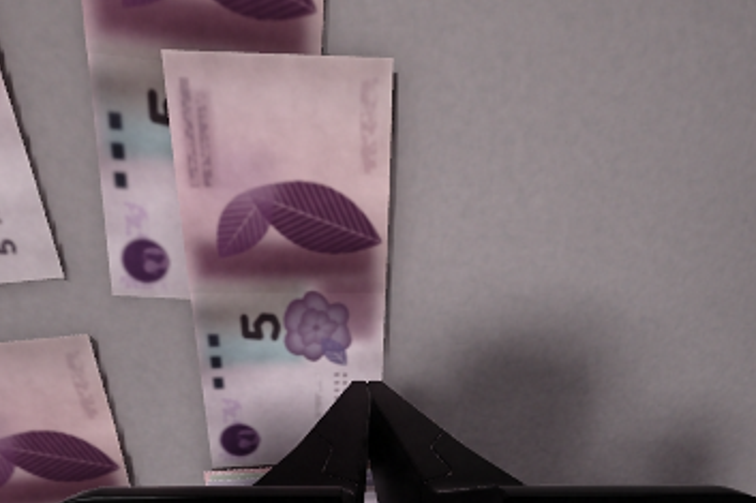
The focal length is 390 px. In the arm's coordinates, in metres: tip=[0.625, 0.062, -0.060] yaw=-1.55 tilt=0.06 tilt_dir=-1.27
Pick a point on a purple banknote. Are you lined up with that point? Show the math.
Purple banknote: pixel (262, 118)
Spot straight below the gripper: (356, 360)
Error right in the picture ≈ -0.029 m
Error up in the picture ≈ 0.076 m
Picture right, in the arm's axes = (cos(yaw), sin(yaw)) = (cos(-1.55), sin(-1.55)) = (0.021, -1.000)
Picture up, in the arm's axes = (-sin(yaw), cos(yaw)) = (1.000, 0.021)
Move = error right × picture right + error up × picture up = -0.029 × (0.021, -1.000) + 0.076 × (1.000, 0.021) = (0.075, 0.031) m
New position = tip + move = (0.625, 0.062) + (0.075, 0.031) = (0.700, 0.093) m
Length of the move = √(0.075² + 0.031²) = 0.081 m
Lined up (within 0.02 m)? 0.081 ≥ 0.02, so no
